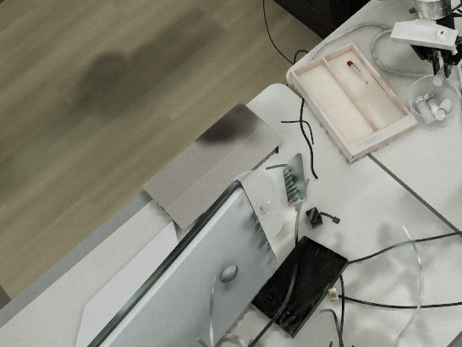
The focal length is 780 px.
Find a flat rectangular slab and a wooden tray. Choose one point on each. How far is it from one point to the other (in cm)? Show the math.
Flat rectangular slab: at (178, 187), depth: about 173.8 cm
Wooden tray: at (376, 106), depth: about 184.2 cm
Difference in the image plane: about 49.0 cm
Depth difference = 184.2 - 173.8 = 10.4 cm
Straight-line distance = sqrt(difference in the image plane^2 + depth difference^2) = sqrt(49.0^2 + 10.4^2) = 50.1 cm
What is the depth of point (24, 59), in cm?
296.0
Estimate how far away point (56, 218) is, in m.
2.598
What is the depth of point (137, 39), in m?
2.949
